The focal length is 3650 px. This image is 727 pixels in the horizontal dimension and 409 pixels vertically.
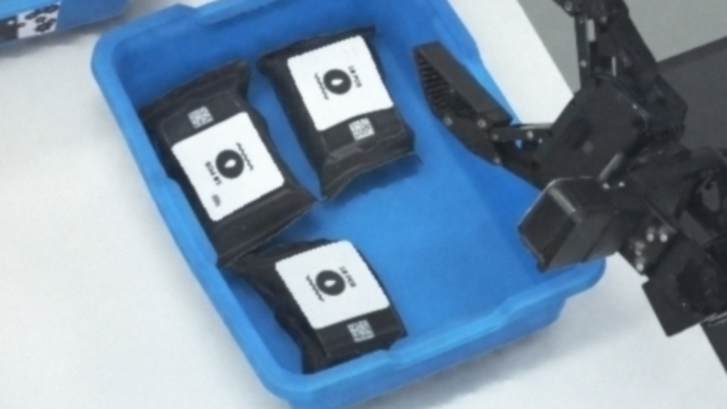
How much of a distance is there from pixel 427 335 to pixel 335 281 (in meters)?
0.093

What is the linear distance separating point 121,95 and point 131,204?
3.36 inches

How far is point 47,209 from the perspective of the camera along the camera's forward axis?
2.433 meters

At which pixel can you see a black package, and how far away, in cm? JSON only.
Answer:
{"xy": [326, 123], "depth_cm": 242.9}

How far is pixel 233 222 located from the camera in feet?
7.860

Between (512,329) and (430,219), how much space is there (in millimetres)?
121

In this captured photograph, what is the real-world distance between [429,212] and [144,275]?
19.5cm

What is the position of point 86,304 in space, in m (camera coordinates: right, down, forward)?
(-0.181, 0.065, 2.387)

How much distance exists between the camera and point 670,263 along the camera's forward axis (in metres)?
2.072

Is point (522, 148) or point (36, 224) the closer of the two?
point (522, 148)

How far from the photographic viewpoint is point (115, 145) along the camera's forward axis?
2.465 m

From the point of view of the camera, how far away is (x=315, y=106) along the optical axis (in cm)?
243.8

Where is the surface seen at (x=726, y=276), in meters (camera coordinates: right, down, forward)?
(0.205, 0.041, 2.063)

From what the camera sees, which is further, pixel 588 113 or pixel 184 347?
pixel 184 347

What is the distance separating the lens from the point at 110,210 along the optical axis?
243.3 centimetres

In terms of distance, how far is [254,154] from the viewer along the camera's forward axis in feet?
7.908

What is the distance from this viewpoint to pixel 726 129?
3.130 meters
